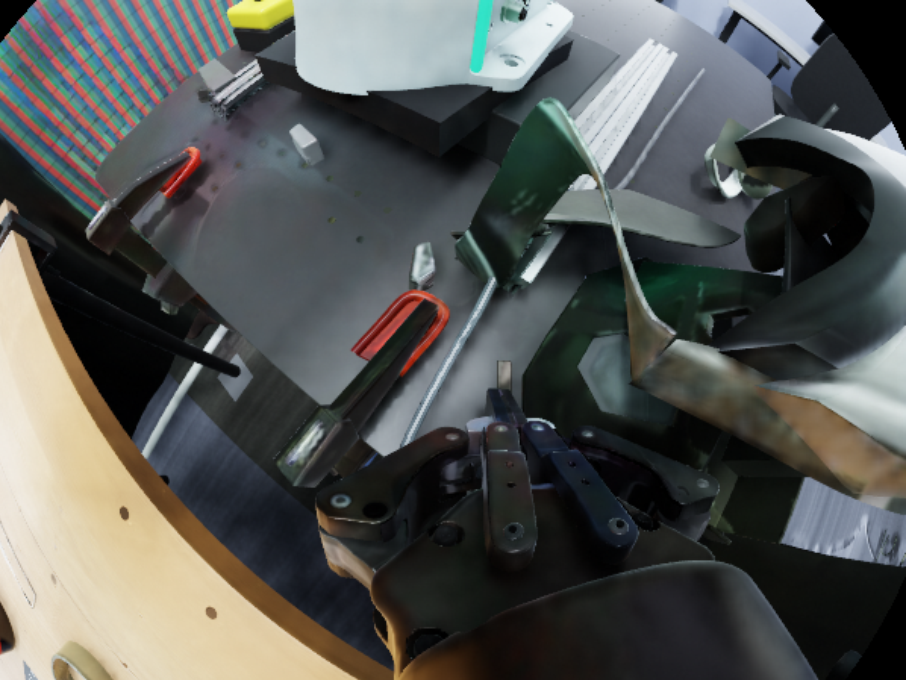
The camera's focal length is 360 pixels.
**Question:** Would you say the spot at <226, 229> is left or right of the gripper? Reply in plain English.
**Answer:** Compared with the jaws, the spot at <226, 229> is off to the left.

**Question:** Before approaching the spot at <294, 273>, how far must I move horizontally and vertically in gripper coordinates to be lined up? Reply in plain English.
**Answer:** The alignment correction needed for the spot at <294, 273> in the gripper's own frame is 113 millimetres left and 60 millimetres up.

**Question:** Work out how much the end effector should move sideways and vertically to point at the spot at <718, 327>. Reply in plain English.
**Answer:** Getting the TCP in line with the spot at <718, 327> takes 166 millimetres right and 37 millimetres up.

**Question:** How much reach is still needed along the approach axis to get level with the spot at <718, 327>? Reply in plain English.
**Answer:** To be level with the spot at <718, 327>, the gripper must still advance 35 millimetres.

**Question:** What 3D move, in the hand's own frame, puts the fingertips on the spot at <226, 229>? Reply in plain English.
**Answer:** The TCP reaches the spot at <226, 229> after a tool-frame translation of 172 millimetres left, 93 millimetres up and 74 millimetres forward.

